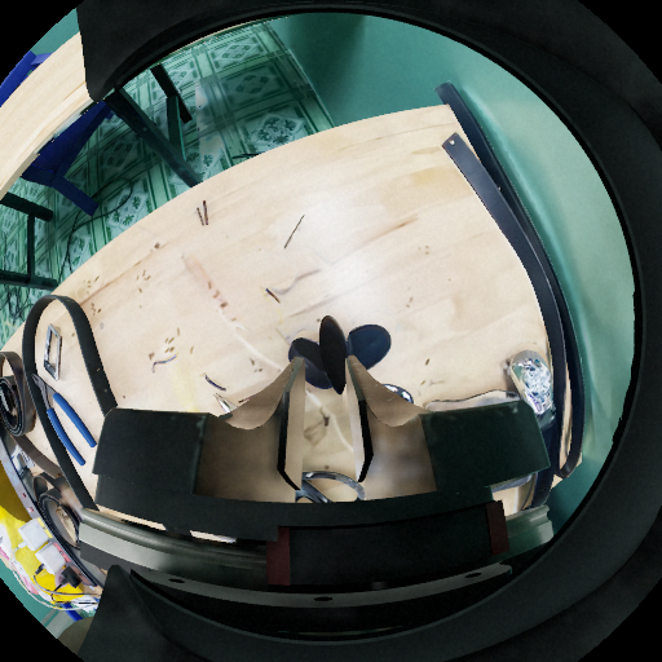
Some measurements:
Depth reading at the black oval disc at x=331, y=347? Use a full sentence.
The camera depth at the black oval disc at x=331, y=347 is 21.8cm.

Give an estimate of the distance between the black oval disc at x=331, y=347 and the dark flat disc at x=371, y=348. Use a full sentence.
Going straight from the black oval disc at x=331, y=347 to the dark flat disc at x=371, y=348 covers 3.1cm.

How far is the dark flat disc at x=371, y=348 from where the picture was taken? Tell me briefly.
The depth of the dark flat disc at x=371, y=348 is 21.6cm.

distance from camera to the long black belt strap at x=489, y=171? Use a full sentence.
The long black belt strap at x=489, y=171 sits 22.9cm from the camera.

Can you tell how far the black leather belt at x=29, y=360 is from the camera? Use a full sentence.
The black leather belt at x=29, y=360 lies at roughly 21.4cm from the camera.

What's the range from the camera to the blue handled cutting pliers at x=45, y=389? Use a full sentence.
The blue handled cutting pliers at x=45, y=389 sits 21.7cm from the camera.

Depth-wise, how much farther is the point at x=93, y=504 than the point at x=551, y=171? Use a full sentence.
Along the optical axis, the point at x=93, y=504 lies beyond the point at x=551, y=171 by 3.7cm.

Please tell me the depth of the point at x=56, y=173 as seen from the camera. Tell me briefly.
Measured from the camera, the point at x=56, y=173 is 49.9cm away.

